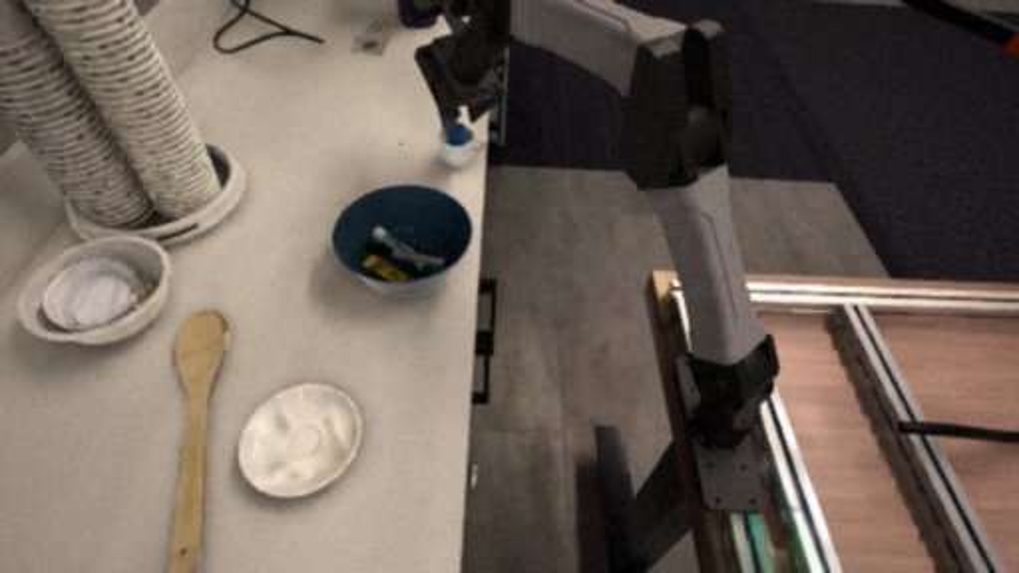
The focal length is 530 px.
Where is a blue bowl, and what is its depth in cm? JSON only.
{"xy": [410, 219], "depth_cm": 75.7}
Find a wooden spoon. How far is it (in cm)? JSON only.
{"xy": [203, 361], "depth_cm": 61.0}
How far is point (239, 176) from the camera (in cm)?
79.5
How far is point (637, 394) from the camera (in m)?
1.58
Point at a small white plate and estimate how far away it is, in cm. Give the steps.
Pixel: (297, 418)
Edges: (238, 440), (360, 440)
Apparent span = 360 - 238 = 122 px
True span ≈ 12.3 cm
Depth = focal length · true span / apparent span = 530 · 12.3 / 122 = 53.4 cm
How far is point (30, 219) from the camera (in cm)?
69.7
